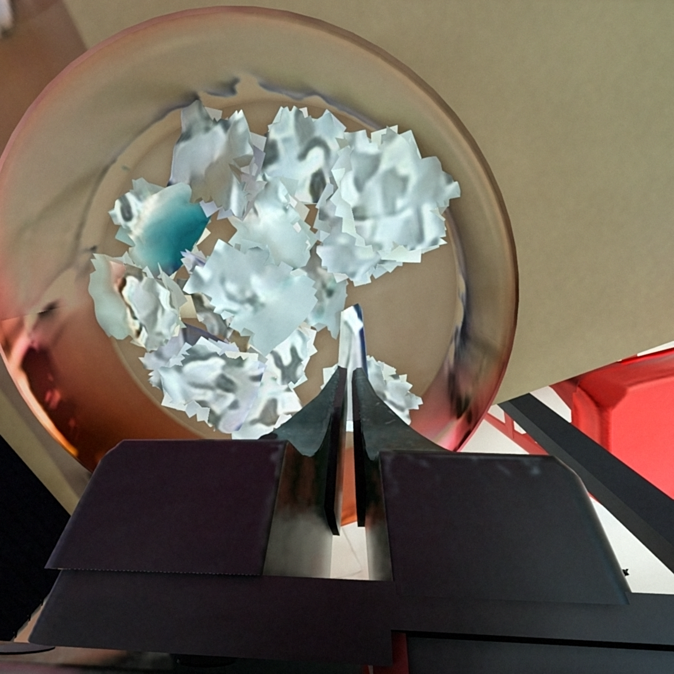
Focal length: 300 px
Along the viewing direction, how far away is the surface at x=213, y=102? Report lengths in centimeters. 18.9 cm
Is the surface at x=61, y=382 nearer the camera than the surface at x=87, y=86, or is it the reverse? the surface at x=87, y=86
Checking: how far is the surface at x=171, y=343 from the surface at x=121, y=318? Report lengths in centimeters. 3.6 cm
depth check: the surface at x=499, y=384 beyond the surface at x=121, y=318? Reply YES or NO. NO
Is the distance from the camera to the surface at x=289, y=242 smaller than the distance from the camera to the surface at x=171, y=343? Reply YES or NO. YES
